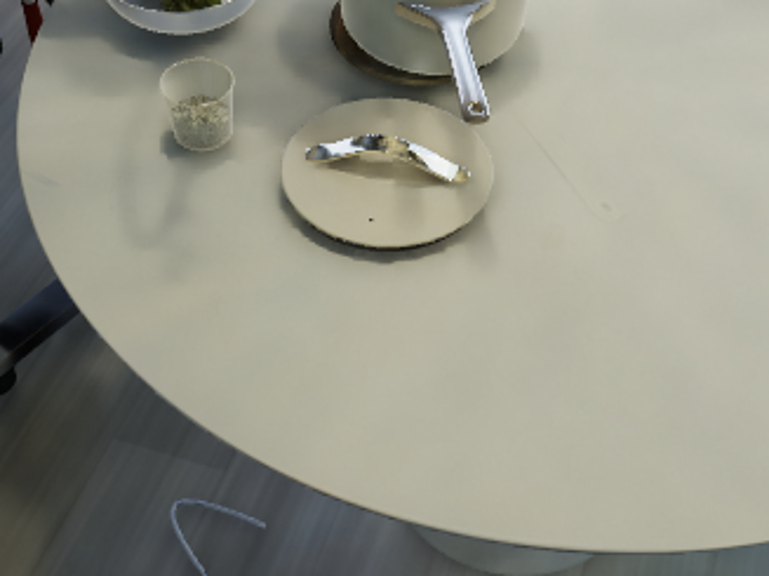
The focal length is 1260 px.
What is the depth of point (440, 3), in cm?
120.6
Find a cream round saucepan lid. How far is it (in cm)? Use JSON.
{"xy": [389, 191], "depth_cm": 117.5}
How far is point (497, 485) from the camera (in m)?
0.994
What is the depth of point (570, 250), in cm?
116.5
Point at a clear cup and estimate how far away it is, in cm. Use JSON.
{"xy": [208, 132], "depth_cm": 120.2}
